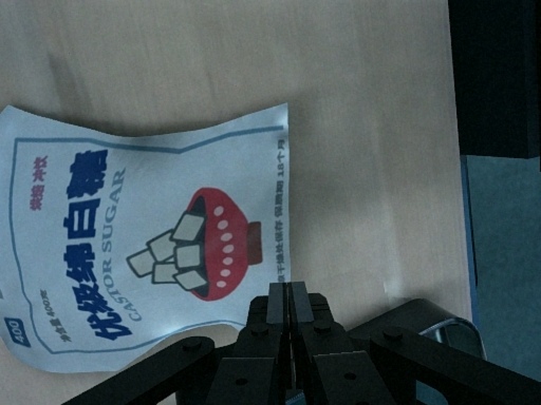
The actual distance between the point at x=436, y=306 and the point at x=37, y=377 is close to 24.3 cm.
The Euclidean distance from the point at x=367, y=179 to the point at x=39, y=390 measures 22.7 cm.
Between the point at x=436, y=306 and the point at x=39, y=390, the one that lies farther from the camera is the point at x=436, y=306.
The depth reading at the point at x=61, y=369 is 21.8 cm.
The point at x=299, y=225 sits 24.5 cm from the camera.
